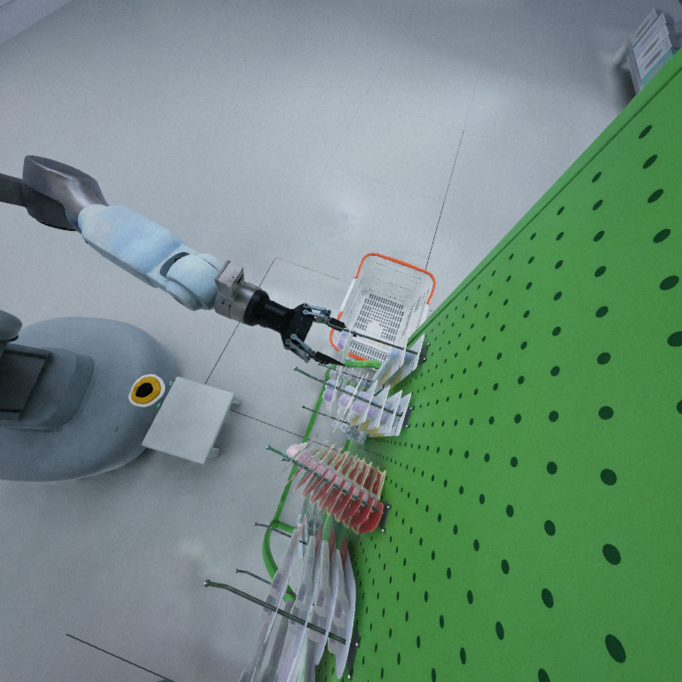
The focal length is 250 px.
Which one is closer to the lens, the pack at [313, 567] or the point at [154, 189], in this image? pack at [313, 567]
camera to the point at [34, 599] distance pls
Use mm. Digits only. 826
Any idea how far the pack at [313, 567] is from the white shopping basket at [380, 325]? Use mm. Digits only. 1021
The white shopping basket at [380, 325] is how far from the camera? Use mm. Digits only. 1265
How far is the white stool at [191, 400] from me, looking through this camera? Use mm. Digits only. 902
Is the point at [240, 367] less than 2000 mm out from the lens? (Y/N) Y
